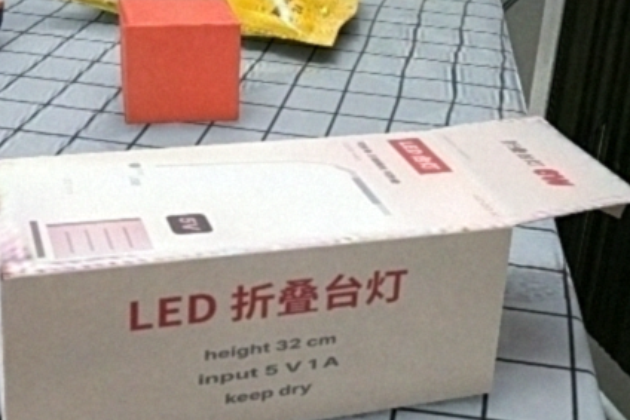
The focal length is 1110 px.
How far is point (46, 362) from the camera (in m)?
0.396
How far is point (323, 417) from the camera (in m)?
0.453
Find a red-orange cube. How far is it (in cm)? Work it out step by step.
Position in the image: (173, 40)
Edges: (120, 59), (240, 59)
Size in pixels = 240 - 120 = 120 px
Real size ≈ 7.6 cm
Distance from the camera = focal length * real size / size in pixels = 1110 * 7.6 / 120 = 70.3 cm
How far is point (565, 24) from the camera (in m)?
1.569
